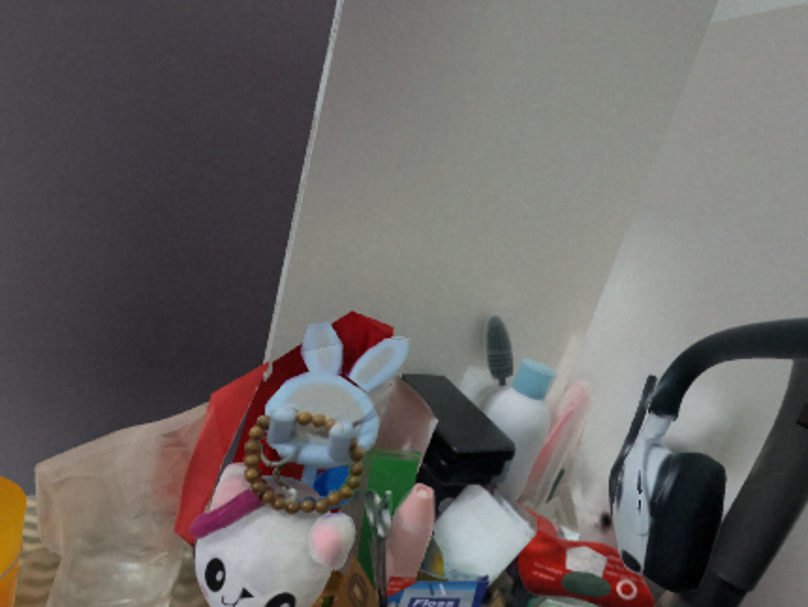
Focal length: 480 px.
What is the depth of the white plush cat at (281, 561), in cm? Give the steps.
True size ≈ 9.4 cm
Edge pixels: (207, 601), (353, 524)
Size in the image = sqrt((353 - 207)^2 + (601 - 524)^2) = 165 px
Depth = focal length * true size / size in the image = 480 * 9.4 / 165 = 27.3 cm
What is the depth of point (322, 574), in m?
0.290
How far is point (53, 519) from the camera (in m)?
0.435
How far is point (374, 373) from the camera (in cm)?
36.9
